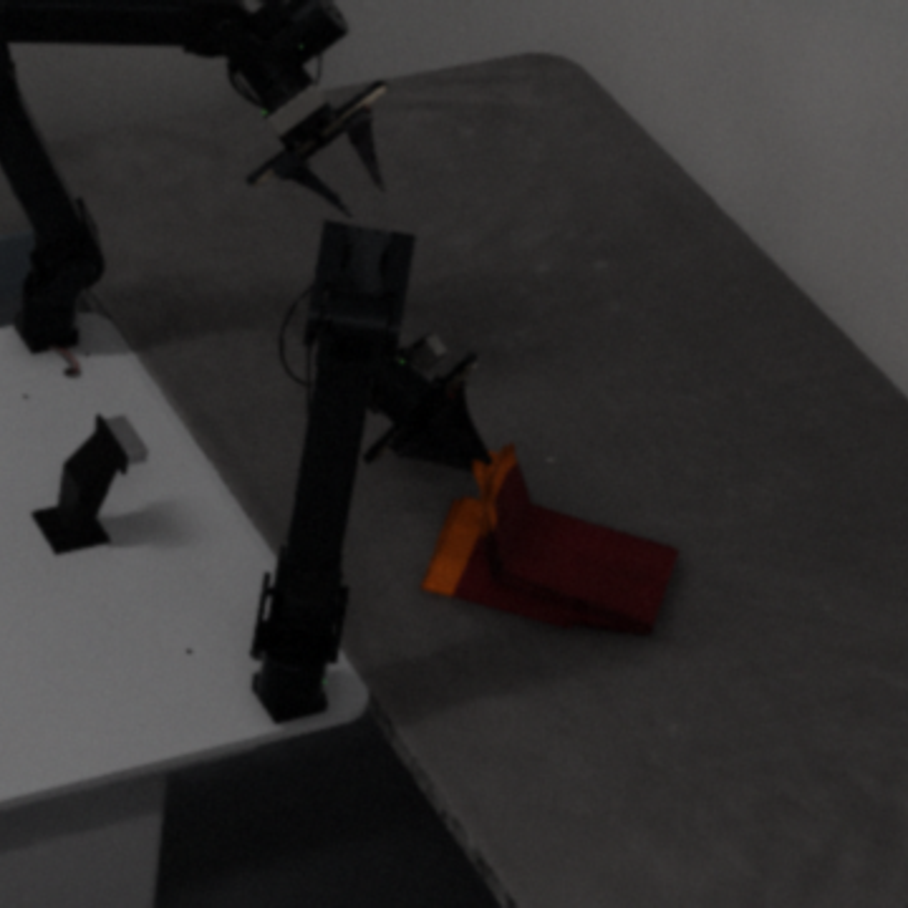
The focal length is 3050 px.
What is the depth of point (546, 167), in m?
3.643
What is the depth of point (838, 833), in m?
2.814
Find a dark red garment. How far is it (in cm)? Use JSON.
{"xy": [591, 586], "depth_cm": 302.8}
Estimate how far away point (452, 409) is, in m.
3.042
